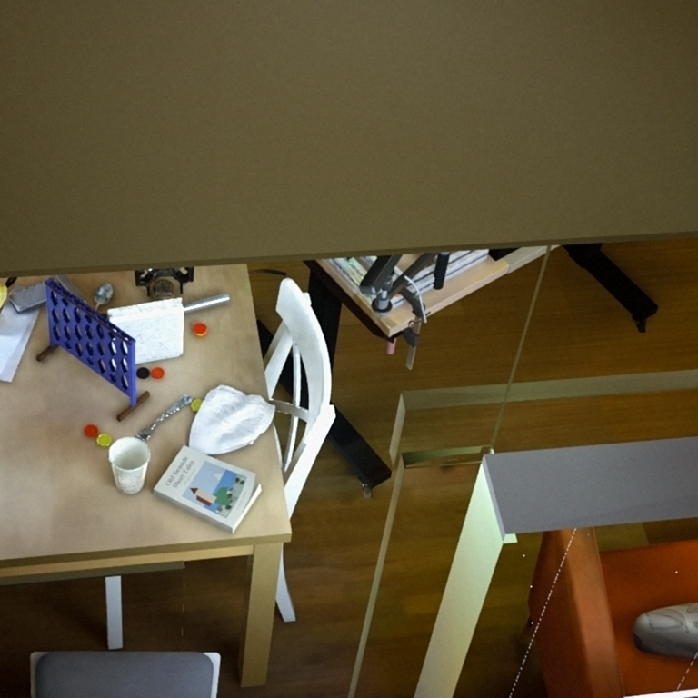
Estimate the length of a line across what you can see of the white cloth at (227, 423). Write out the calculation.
Actual size ≈ 15.9 cm
Edge pixels: (196, 414), (260, 433)
Size in pixels = √((260 − 196)² + (433 − 414)²) = 67 px
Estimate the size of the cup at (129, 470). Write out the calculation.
Actual size ≈ 12.8 cm
Edge pixels: (129, 437), (129, 493)
Size in pixels = 493 − 437 = 56 px
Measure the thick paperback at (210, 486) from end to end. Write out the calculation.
Actual size ≈ 20.2 cm
Edge pixels: (169, 467), (250, 506)
Size in pixels = √((250 − 169)² + (506 − 467)²) = 90 px
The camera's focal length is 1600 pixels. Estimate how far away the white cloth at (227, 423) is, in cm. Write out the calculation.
Distance = focal length × actual size ÷ size in pixels = 1600 × 15.9 ÷ 67 = 379.7 cm
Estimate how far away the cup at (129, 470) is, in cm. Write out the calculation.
Distance = focal length × actual size ÷ size in pixels = 1600 × 12.8 ÷ 56 = 365.7 cm
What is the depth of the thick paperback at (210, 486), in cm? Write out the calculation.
Distance = focal length × actual size ÷ size in pixels = 1600 × 20.2 ÷ 90 = 359.1 cm
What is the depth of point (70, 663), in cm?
352.4
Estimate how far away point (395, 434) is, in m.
1.994
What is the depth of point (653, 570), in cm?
388.2
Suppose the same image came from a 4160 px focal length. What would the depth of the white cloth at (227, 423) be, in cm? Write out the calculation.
Distance = focal length × actual size ÷ size in pixels = 4160 × 15.9 ÷ 67 = 987.2 cm
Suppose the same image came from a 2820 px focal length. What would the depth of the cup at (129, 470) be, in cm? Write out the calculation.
Distance = focal length × actual size ÷ size in pixels = 2820 × 12.8 ÷ 56 = 644.6 cm
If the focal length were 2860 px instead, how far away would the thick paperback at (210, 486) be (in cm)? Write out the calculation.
Distance = focal length × actual size ÷ size in pixels = 2860 × 20.2 ÷ 90 = 641.9 cm
